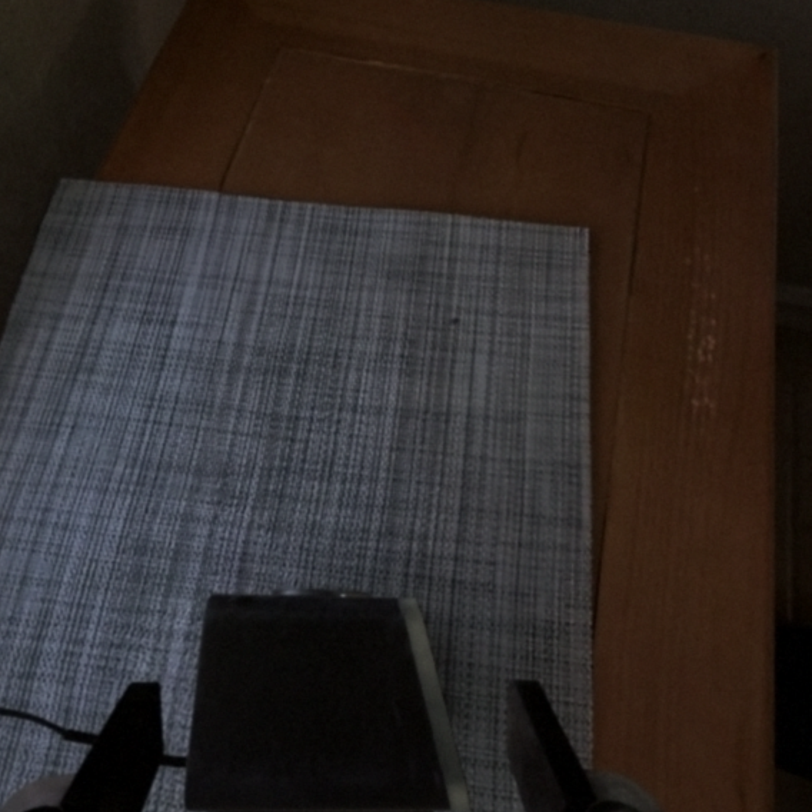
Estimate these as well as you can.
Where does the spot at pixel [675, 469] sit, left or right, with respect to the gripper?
Right.

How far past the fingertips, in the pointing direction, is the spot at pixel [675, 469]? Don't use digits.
Six inches.

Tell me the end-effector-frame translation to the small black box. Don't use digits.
Zero inches left; one inch down; zero inches forward.

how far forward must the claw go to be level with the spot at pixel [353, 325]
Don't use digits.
Eight inches.

